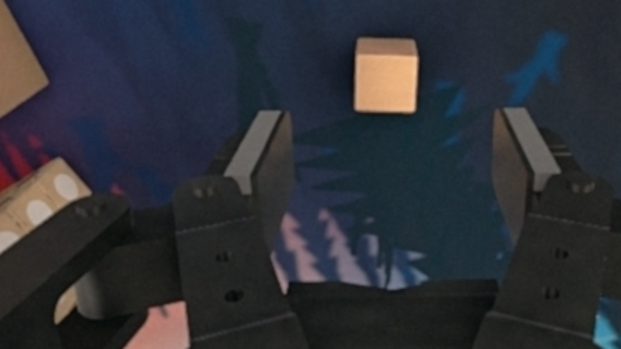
Give the depth of the tiny wooden block @ (397, 72) relative to the camera.

20.2 cm

How much jaw opening does the tiny wooden block @ (397, 72) require?

1.9 cm

